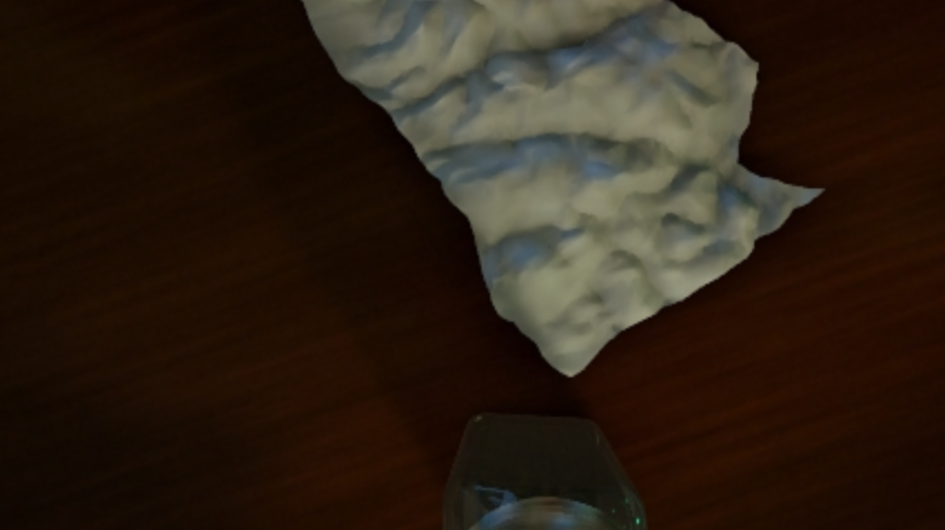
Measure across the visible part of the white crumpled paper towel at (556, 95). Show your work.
Physical span ~ 9.3 cm
Opposite edges: (435, 176), (685, 11)
Span in pixels = sqrt((685 - 435)**2 + (176 - 11)**2) = 300 px
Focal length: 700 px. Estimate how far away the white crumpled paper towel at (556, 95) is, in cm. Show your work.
Distance from the camera = focal length * physical span / span in pixels = 700 * 9.3 / 300 = 21.7 cm
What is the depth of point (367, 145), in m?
0.230
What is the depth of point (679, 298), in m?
0.222
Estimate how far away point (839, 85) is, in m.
0.228
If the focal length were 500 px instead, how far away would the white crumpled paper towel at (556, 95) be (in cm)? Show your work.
Distance from the camera = focal length * physical span / span in pixels = 500 * 9.3 / 300 = 15.5 cm
